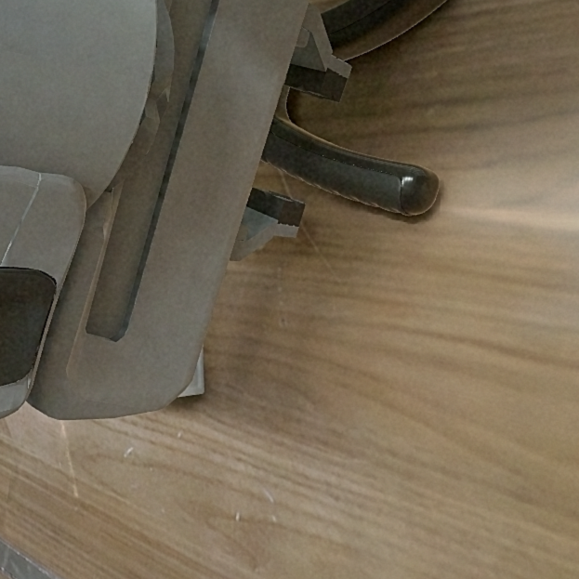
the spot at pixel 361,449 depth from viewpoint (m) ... 0.272
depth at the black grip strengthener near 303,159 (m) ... 0.267
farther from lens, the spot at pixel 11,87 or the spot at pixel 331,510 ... spot at pixel 331,510
